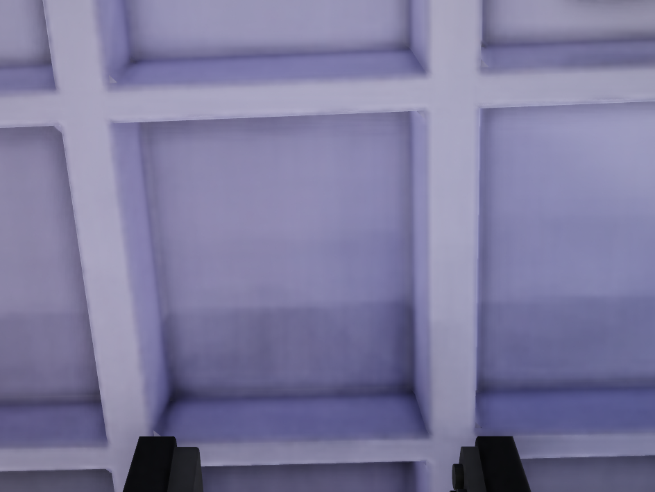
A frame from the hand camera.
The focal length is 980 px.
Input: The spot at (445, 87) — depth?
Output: 14.2 centimeters from the camera.
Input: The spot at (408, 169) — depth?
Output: 15.9 centimeters from the camera.
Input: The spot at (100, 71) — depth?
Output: 14.2 centimeters from the camera.
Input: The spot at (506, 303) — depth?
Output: 16.8 centimeters from the camera.
